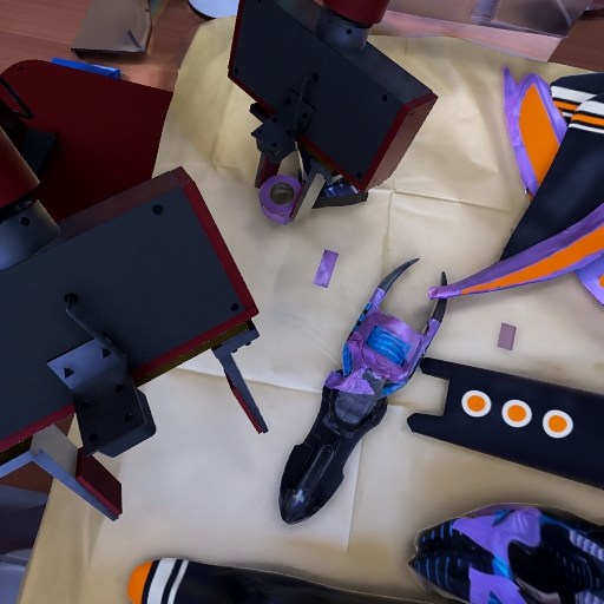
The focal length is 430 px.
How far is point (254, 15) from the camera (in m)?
0.318
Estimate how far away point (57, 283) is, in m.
0.177
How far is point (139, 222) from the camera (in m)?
0.179
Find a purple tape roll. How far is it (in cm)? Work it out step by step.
Pixel: (278, 188)
Edge pixels: (271, 219), (284, 174)
Apparent span = sqrt((284 - 271)**2 + (219 - 174)**2) = 47 px
Actual span ~ 4.6 cm
Depth = focal length * actual span / apparent span = 430 * 4.6 / 47 = 42.1 cm
